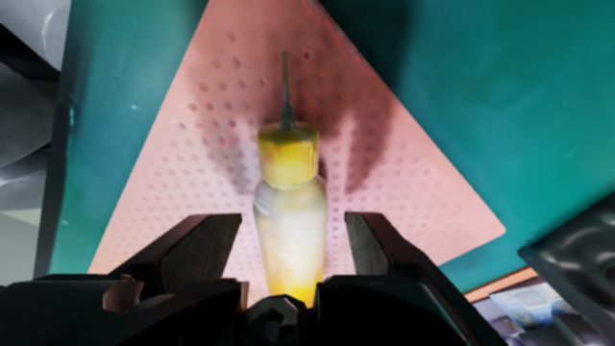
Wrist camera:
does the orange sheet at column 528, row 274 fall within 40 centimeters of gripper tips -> Yes
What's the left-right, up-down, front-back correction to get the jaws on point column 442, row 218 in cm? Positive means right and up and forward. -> 8.5, -1.3, 1.5
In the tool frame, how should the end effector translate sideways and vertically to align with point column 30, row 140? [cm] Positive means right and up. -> -24.8, 2.8
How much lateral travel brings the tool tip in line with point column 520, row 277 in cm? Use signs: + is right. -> 16.5
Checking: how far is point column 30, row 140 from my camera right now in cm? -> 17.7
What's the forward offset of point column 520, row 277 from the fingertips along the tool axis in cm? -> 3.4
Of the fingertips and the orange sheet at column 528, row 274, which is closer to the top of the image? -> The fingertips
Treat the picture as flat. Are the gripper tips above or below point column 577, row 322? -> Above
